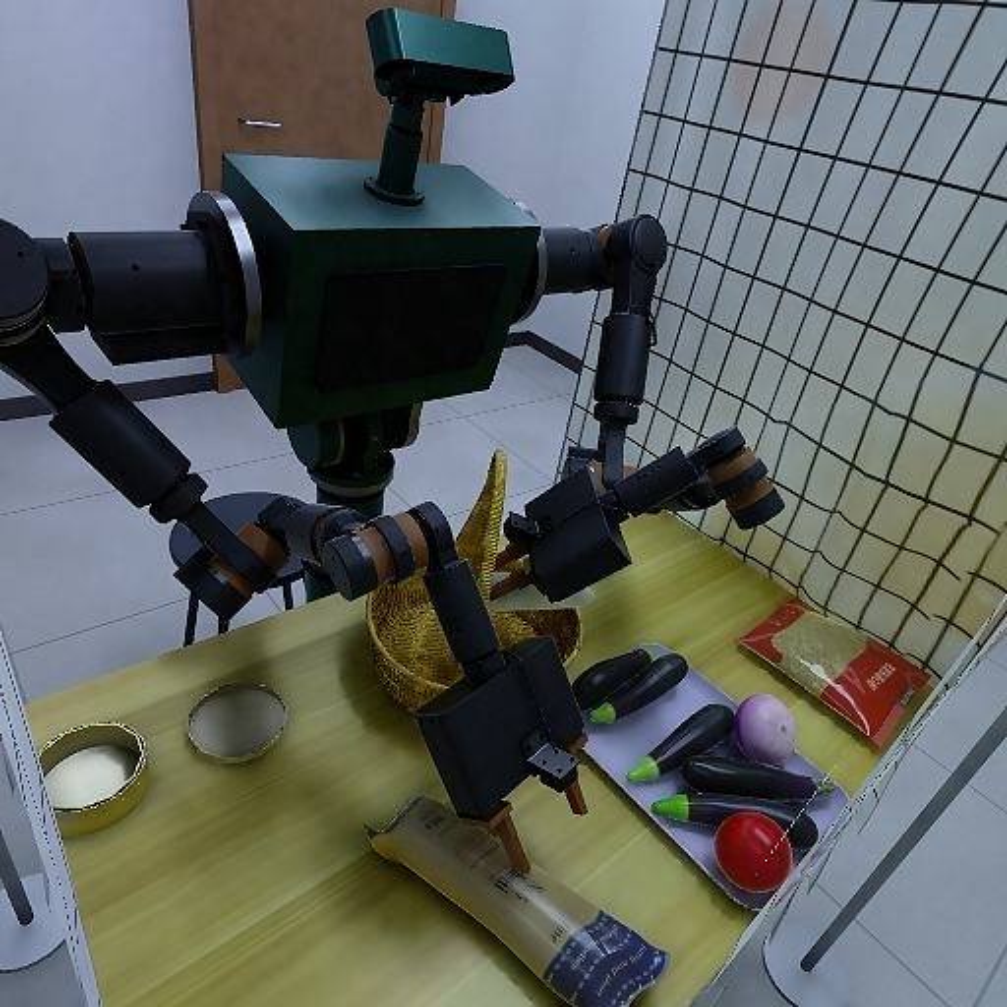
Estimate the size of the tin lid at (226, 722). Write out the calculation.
Actual size ≈ 9.9 cm
Edges: (187, 722), (285, 722)
Size in the image = 285 − 187 = 98 px
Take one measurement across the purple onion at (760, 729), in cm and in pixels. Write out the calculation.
Actual size ≈ 7.1 cm
Edges: (734, 729), (796, 729)
Size in the image = 796 − 734 = 62 px
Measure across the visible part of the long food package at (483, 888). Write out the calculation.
Actual size ≈ 25.0 cm
Edges: (386, 824), (640, 992)
Size in the image = √((640 − 386)² + (992 − 824)²) = 305 px
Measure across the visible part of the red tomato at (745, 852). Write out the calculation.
Actual size ≈ 7.0 cm
Edges: (714, 852), (792, 852)
Size in the image = 792 − 714 = 78 px
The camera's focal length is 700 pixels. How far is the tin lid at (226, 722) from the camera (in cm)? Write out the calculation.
Depth = focal length × actual size / size in the image = 700 × 9.9 / 98 = 70.7 cm
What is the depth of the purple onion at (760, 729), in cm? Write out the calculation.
Depth = focal length × actual size / size in the image = 700 × 7.1 / 62 = 80.2 cm
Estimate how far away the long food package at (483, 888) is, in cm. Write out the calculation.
Depth = focal length × actual size / size in the image = 700 × 25.0 / 305 = 57.4 cm
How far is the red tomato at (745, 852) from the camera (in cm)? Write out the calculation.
Depth = focal length × actual size / size in the image = 700 × 7.0 / 78 = 62.8 cm
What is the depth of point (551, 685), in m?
0.62
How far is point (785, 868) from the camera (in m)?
0.65
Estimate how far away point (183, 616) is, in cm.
186.1
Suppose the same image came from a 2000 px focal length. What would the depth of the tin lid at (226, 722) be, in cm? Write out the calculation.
Depth = focal length × actual size / size in the image = 2000 × 9.9 / 98 = 202.0 cm
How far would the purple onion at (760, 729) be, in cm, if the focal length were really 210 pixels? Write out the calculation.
Depth = focal length × actual size / size in the image = 210 × 7.1 / 62 = 24.0 cm
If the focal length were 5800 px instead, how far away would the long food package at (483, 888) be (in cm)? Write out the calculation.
Depth = focal length × actual size / size in the image = 5800 × 25.0 / 305 = 475.4 cm
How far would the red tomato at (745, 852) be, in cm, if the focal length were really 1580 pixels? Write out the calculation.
Depth = focal length × actual size / size in the image = 1580 × 7.0 / 78 = 141.8 cm
